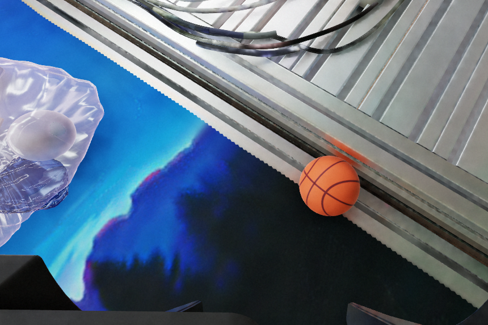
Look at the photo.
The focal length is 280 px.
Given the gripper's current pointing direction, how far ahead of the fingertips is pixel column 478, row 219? 101 mm
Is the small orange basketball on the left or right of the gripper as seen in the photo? right
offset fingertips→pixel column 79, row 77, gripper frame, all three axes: left 265 mm, then up 87 mm, then forward 273 mm
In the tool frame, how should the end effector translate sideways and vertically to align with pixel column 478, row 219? right 176 mm, then down 15 mm
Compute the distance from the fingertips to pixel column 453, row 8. 363 mm
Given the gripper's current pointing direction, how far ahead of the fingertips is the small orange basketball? 126 mm
